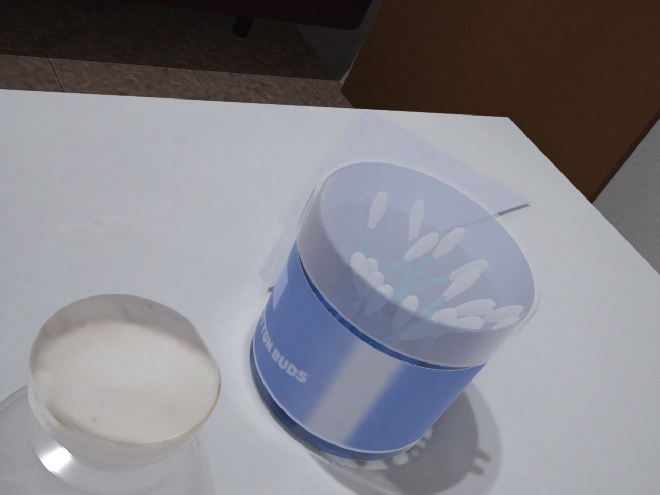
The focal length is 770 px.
how far is it the point at (396, 425) to the point at (541, 170)
[cm]
29.0cm
Estimate the distance from the camera to the point at (327, 454). [cm]
26.2cm
How far from the camera would you say the point at (587, 412) is? [cm]
33.3cm
Which of the point at (232, 357) and the point at (541, 170) is at the greater distance from the camera?
the point at (541, 170)
Is the point at (643, 173) in excess of 300cm from the lens?
no
Tell me the distance from the viewpoint to the point at (396, 425). [cm]
24.9cm
depth of the point at (62, 233)
[cm]
28.7cm
Estimate the true distance between the point at (587, 412) and the point at (232, 357). [cm]
16.0cm
